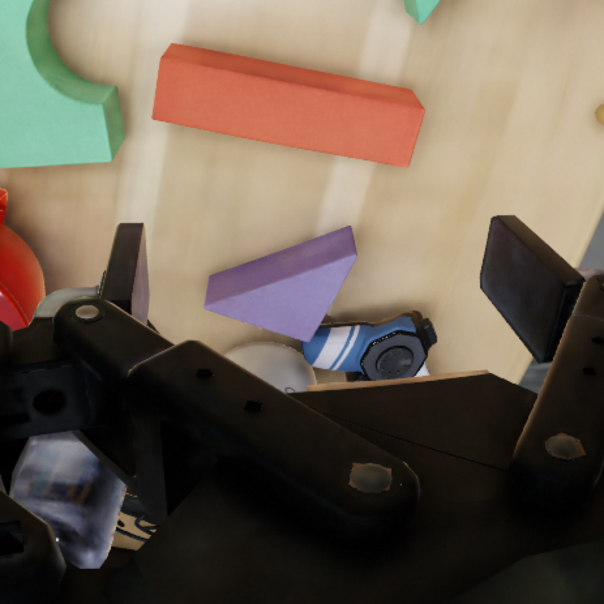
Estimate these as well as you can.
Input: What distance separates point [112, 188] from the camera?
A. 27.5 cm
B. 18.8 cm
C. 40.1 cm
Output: C. 40.1 cm
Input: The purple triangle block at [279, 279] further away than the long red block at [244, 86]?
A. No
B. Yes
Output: B. Yes
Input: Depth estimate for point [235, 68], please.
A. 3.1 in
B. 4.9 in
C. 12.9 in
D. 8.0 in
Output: C. 12.9 in
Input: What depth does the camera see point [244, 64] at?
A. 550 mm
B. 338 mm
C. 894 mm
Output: B. 338 mm
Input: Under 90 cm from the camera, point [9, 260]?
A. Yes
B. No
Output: A. Yes
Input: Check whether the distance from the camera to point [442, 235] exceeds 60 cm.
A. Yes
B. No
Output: B. No
